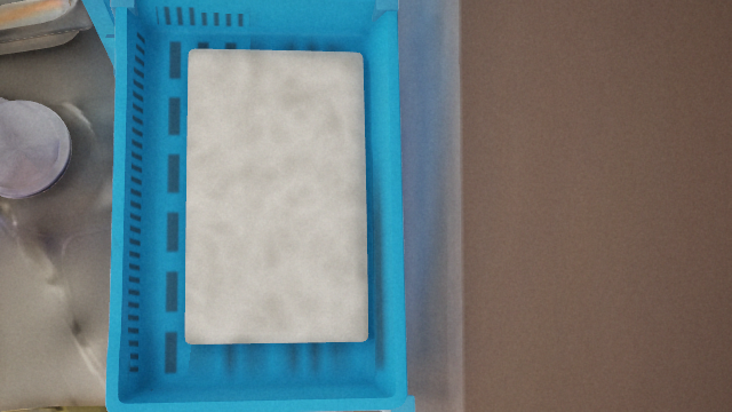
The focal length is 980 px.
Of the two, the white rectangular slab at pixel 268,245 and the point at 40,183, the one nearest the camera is the white rectangular slab at pixel 268,245.
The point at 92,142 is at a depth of 97.9 centimeters.
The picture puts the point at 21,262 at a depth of 95.1 centimeters.
